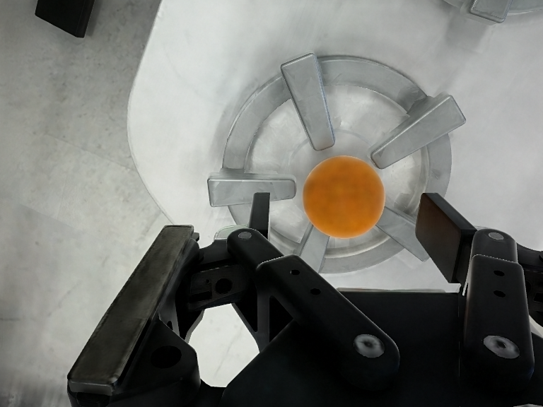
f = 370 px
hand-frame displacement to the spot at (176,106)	8.6 cm to the left, 3.5 cm up, 5.8 cm forward
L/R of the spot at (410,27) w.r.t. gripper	right
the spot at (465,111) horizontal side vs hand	right
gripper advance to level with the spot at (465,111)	5.6 cm
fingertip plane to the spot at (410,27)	5.7 cm
